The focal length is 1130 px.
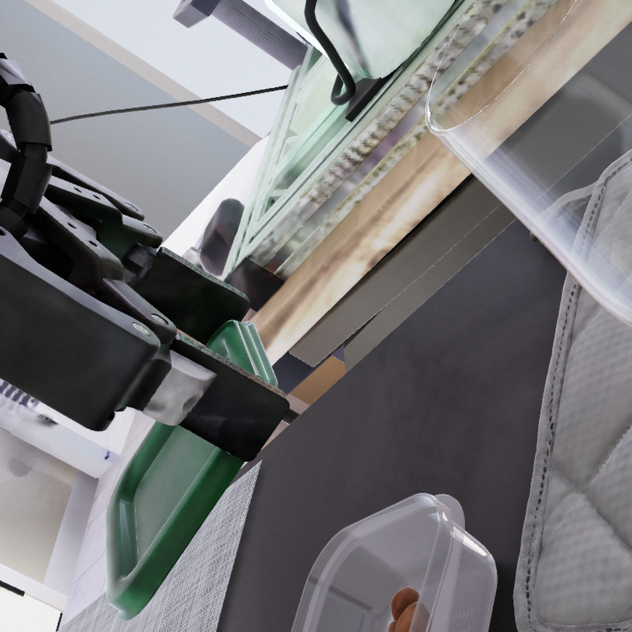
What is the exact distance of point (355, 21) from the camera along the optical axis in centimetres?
69.9

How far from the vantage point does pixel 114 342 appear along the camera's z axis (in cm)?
27.2

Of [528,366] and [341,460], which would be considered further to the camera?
[341,460]

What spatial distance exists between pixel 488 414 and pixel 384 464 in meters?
0.072

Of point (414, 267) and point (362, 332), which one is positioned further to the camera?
point (362, 332)

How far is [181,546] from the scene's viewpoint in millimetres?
327

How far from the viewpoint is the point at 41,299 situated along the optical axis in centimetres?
26.8

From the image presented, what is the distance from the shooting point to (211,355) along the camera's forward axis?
30.6 cm

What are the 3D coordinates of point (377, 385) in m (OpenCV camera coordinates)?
(0.030, 0.034, 0.543)

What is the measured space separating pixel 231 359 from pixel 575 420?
0.111 meters

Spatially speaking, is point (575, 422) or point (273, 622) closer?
point (575, 422)

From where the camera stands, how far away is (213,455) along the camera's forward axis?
1.075 feet

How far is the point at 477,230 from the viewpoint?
74.1 cm

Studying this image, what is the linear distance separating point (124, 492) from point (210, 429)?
0.336 feet

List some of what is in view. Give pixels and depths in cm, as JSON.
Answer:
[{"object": "green square lid", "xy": [135, 520], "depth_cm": 38.2}]

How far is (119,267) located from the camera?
1.012ft

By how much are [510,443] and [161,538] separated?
0.139 meters

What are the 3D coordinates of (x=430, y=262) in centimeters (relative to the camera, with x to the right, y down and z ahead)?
(7.7, -3.6, 75.9)
